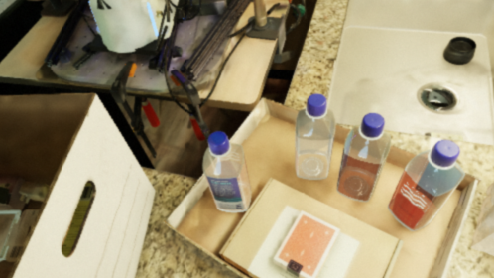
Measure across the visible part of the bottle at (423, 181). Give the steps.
Physical span ≈ 7.1 cm
Edges: (404, 167), (448, 198)
Span in pixels = √((448 − 404)² + (198 − 167)²) = 54 px
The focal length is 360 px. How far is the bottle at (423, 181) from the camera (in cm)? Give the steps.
Distance = focal length × physical span ÷ span in pixels = 360 × 7.1 ÷ 54 = 47.3 cm
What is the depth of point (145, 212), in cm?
63.9
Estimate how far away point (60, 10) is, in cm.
100.5
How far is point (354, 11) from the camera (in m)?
1.067
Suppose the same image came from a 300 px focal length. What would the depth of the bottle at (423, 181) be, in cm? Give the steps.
Distance = focal length × physical span ÷ span in pixels = 300 × 7.1 ÷ 54 = 39.4 cm
